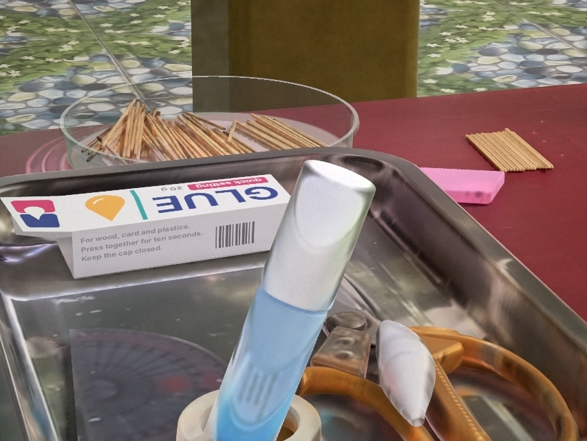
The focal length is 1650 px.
For my depth test, please say which of the white glue box at (194, 219) and the spot at (318, 180) is the farther object.
The white glue box at (194, 219)

The spot at (307, 317) and the spot at (483, 297): which one is nearer to the camera?
The spot at (307, 317)

Tell me how far into the scene the spot at (300, 371) sits, measured from the camera. Answer in mm.
Approx. 507 mm

